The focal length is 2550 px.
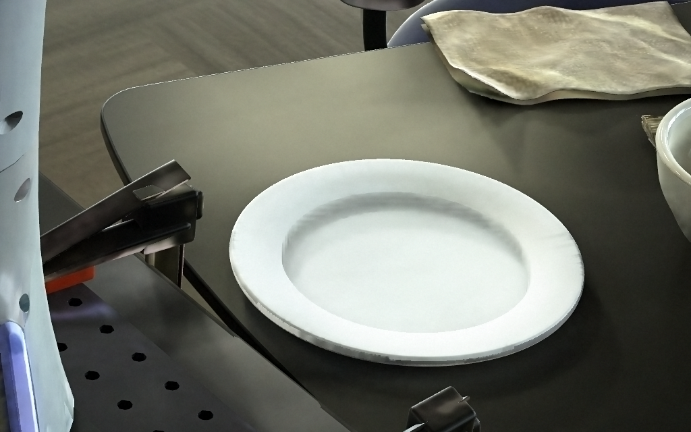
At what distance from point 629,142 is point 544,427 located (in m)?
0.29

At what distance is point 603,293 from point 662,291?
0.03 meters

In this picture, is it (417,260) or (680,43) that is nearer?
(417,260)

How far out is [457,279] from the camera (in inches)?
54.70

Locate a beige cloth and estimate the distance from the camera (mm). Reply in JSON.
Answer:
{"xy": [575, 40], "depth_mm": 1619}

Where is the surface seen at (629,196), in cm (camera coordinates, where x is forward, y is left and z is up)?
(148.0, -16.5, 1.2)

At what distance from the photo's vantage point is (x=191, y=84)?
154.7 centimetres

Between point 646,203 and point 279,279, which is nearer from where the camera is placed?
point 279,279

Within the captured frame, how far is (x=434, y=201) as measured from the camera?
144.6 cm

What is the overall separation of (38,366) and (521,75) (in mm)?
639

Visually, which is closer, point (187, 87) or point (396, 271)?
point (396, 271)

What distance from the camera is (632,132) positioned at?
154.1 centimetres

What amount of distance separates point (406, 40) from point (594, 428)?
2.596 ft

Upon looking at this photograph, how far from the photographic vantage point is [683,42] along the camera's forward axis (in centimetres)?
162.6

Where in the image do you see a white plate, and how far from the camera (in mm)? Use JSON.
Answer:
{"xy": [368, 254], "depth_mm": 1403}

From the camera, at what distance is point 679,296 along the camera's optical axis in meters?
1.40

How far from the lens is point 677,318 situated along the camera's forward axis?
1379 millimetres

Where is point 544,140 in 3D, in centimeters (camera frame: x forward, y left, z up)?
(152.5, -11.9, 4.5)

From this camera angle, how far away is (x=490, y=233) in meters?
1.43
